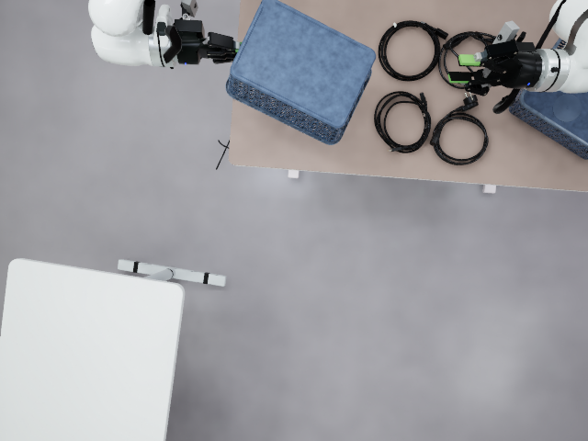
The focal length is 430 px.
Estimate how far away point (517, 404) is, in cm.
212.3
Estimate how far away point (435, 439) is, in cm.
216.4
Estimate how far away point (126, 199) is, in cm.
226.9
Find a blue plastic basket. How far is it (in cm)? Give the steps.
Position in the image: (282, 40)
Edges: (241, 42), (359, 100)
Size in pixels = √((359 - 241)² + (100 - 42)²) = 131 px
True size ≈ 27.8 cm
Depth = focal length · true size / size in pixels = 430 · 27.8 / 131 = 91.3 cm
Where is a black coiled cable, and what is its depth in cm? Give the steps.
Position in the image: (428, 121)
Edges: (402, 91), (402, 153)
Size in pixels = 153 - 91 = 62 px
True size ≈ 18.1 cm
Depth = focal length · true size / size in pixels = 430 · 18.1 / 62 = 125.5 cm
